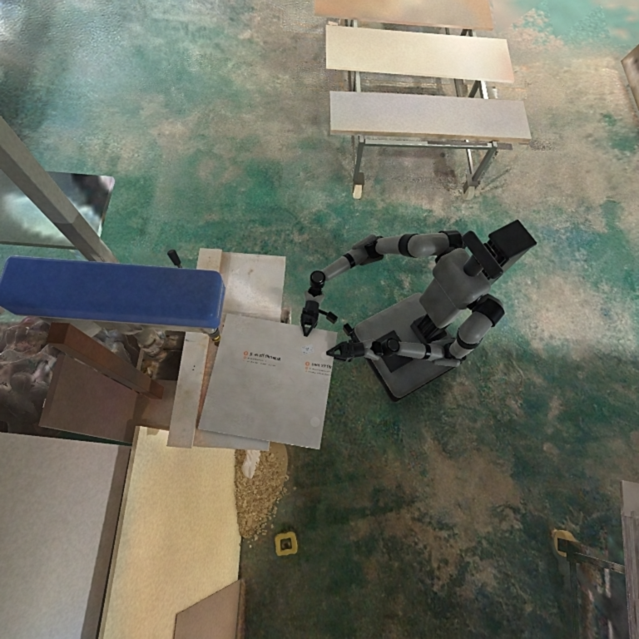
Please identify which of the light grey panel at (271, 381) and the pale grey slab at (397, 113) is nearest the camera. light grey panel
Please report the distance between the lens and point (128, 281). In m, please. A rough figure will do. 1.2
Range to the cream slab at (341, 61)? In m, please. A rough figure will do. 2.6
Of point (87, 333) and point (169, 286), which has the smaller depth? point (169, 286)
